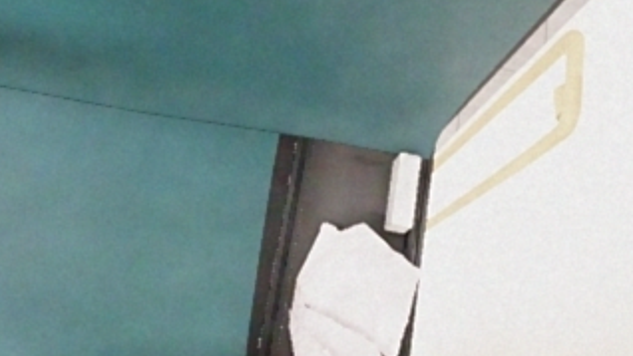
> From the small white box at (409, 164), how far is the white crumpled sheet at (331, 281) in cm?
16.3 cm
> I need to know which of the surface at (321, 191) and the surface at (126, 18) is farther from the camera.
the surface at (321, 191)
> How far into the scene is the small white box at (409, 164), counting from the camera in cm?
67.8 cm
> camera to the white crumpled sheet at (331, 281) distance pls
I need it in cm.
63.6 cm
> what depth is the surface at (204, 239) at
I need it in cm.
64.7 cm
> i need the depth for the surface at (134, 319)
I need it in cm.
60.9 cm
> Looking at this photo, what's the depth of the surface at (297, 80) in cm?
61.9 cm
